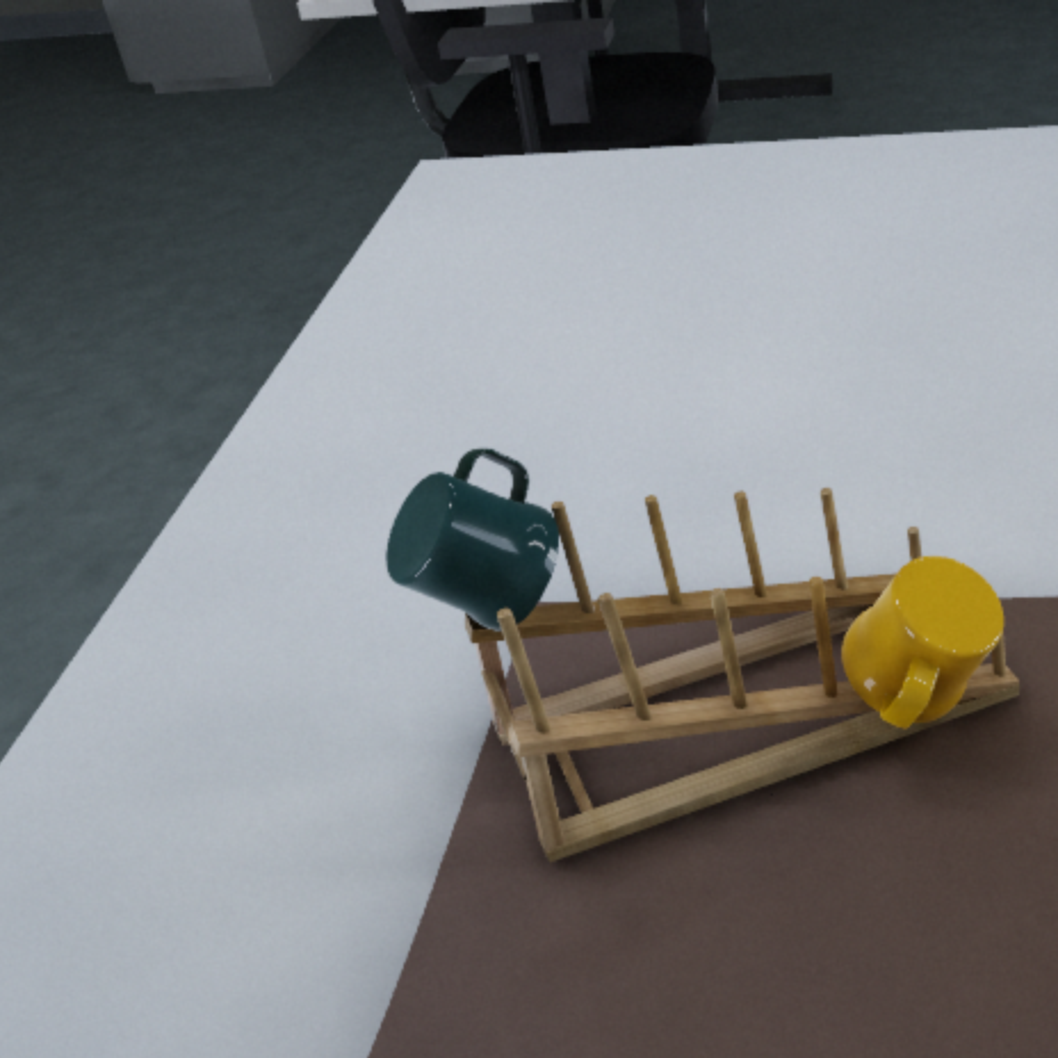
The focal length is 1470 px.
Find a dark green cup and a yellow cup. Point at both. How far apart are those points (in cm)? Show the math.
Dark green cup: pixel (489, 539), depth ≈ 79.9 cm
Yellow cup: pixel (936, 623), depth ≈ 80.0 cm
Offset in the image plane ≈ 24.7 cm
Depth offset = 80.0 − 79.9 = 0.1 cm
Straight-line distance = √(offset in the image plane² + depth offset²) = √(24.7² + 0.1²) = 24.7 cm
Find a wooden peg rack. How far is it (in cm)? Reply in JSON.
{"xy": [564, 730], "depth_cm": 78.1}
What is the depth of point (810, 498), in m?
1.08
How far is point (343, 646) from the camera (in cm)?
100.1
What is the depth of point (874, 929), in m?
0.76
